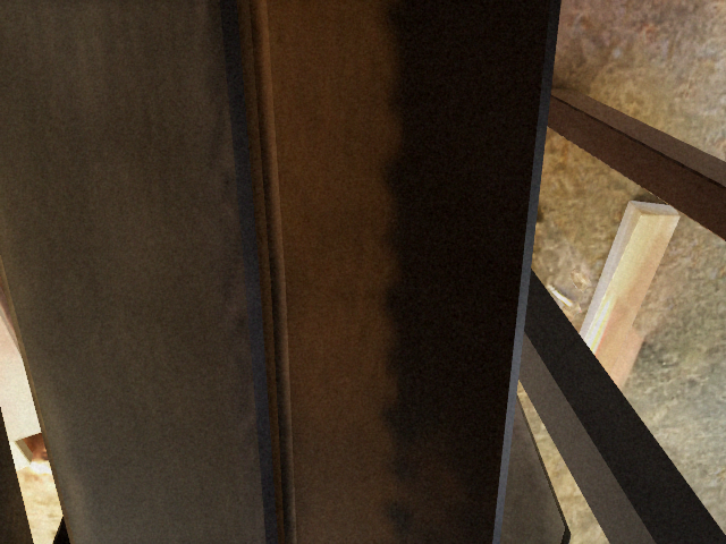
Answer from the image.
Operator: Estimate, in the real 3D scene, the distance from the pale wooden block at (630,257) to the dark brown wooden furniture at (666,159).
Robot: 38.2 centimeters
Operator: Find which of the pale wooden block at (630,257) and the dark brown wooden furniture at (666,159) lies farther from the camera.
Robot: The pale wooden block
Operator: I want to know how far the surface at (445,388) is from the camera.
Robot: 5.6 centimeters
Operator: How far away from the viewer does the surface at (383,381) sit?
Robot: 5.5 centimeters
